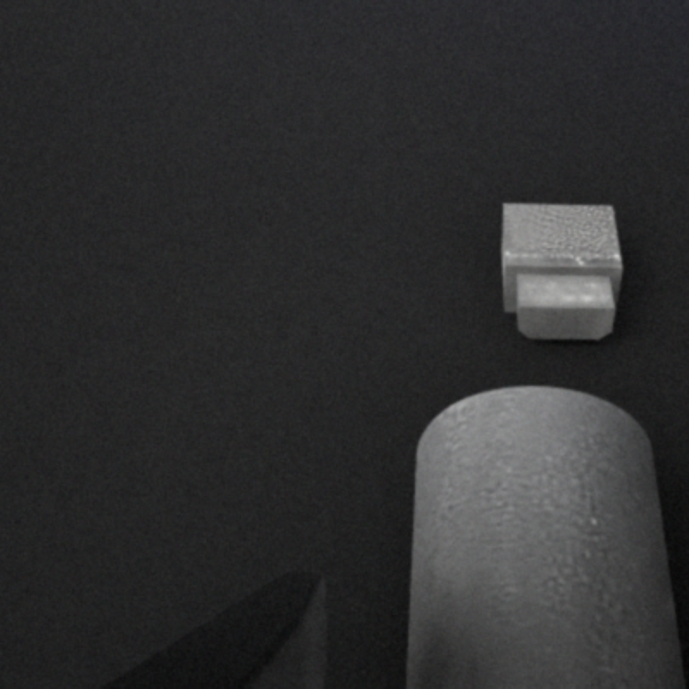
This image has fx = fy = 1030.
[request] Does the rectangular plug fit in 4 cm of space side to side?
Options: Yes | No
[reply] Yes
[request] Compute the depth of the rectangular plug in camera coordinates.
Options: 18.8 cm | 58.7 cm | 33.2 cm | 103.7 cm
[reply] 18.8 cm
